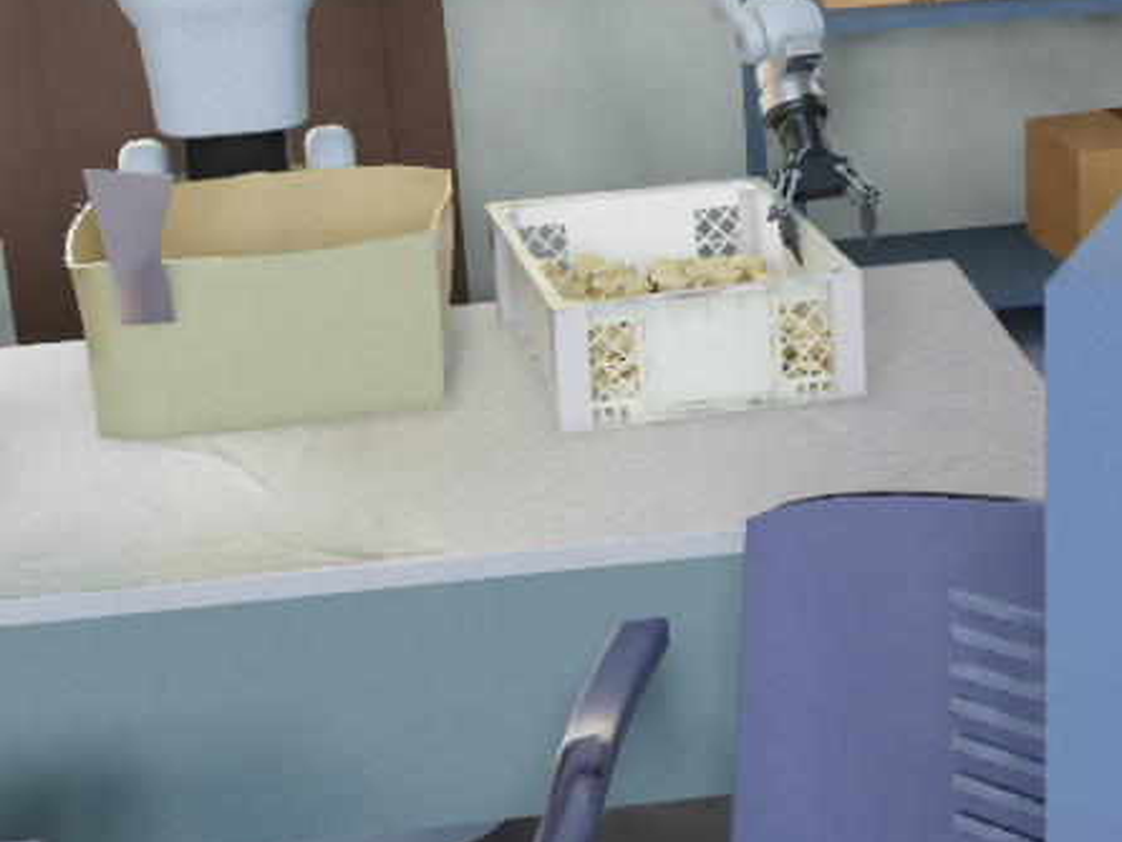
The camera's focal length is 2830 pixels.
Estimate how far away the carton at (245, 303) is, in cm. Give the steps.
True size ≈ 37.9 cm
Opposite edges: (78, 305), (448, 301)
Apparent size = √((448 − 78)² + (305 − 301)²) = 370 px
Distance from the camera = focal length × true size / apparent size = 2830 × 37.9 / 370 = 289.9 cm
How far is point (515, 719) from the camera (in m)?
2.693
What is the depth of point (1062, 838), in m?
1.593
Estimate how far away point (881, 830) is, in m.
2.480
